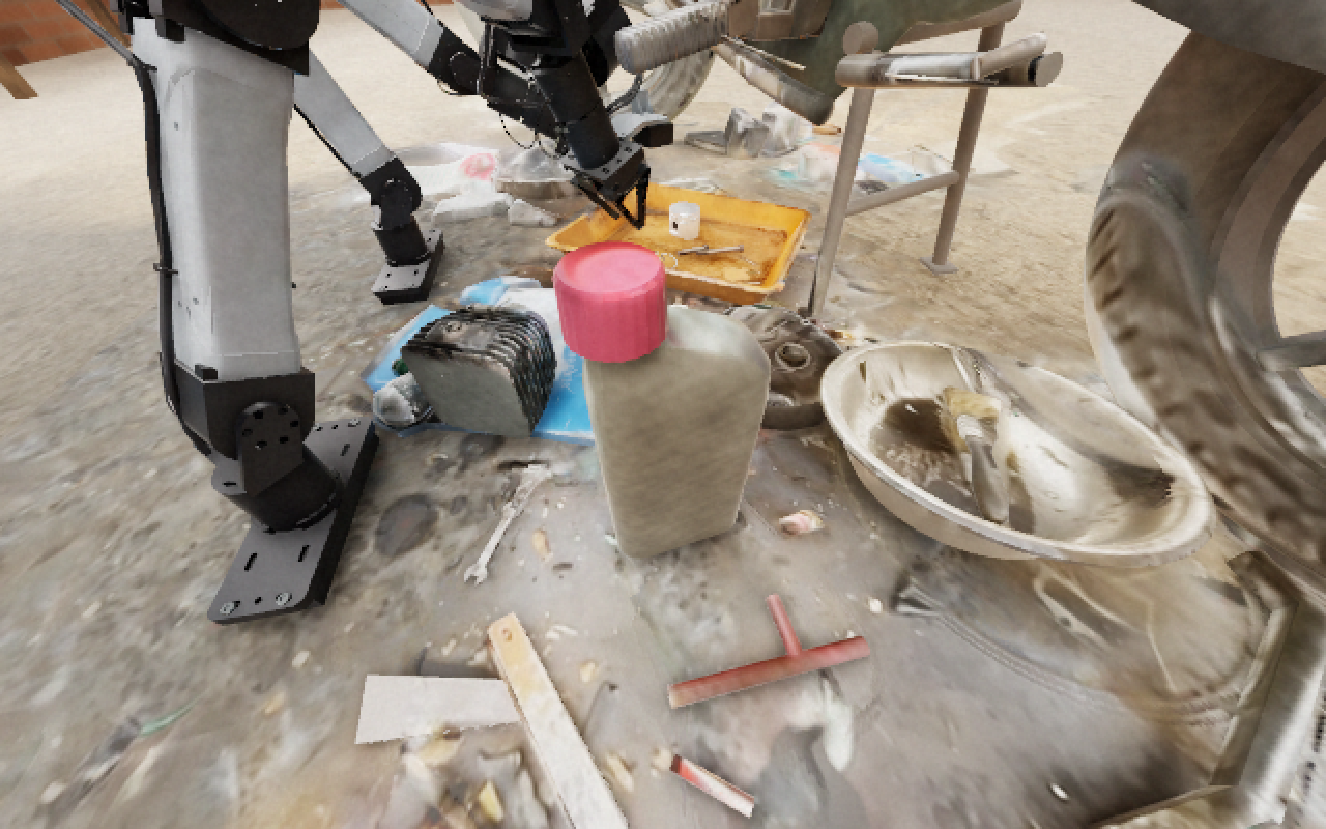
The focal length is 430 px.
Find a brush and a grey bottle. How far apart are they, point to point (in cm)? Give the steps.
Brush: pixel (981, 415), depth ≈ 42.5 cm
Grey bottle: pixel (666, 492), depth ≈ 29.9 cm
Offset across the image ≈ 31.3 cm
Depth offset = 42.5 − 29.9 = 12.6 cm
Total distance = √(offset across the image² + depth offset²) = √(31.3² + 12.6²) = 33.7 cm
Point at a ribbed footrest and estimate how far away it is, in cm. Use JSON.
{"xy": [699, 32], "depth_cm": 39.9}
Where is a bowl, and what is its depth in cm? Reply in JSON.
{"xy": [1146, 490], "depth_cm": 34.8}
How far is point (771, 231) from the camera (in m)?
0.79
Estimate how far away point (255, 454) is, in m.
0.31
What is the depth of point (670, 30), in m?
0.39
